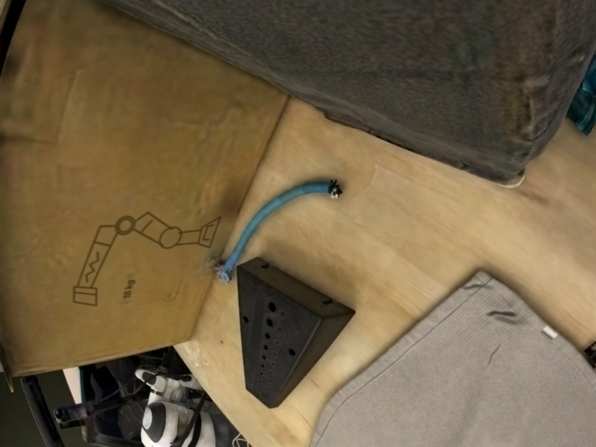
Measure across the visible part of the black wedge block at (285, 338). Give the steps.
Real size ~ 12.1 cm
Edges: (238, 302), (316, 363)
Size in the image = sqrt((316 - 238)**2 + (363 - 302)**2) = 99 px
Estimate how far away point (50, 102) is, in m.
0.175
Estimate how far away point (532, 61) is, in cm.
8.1
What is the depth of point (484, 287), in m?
0.236
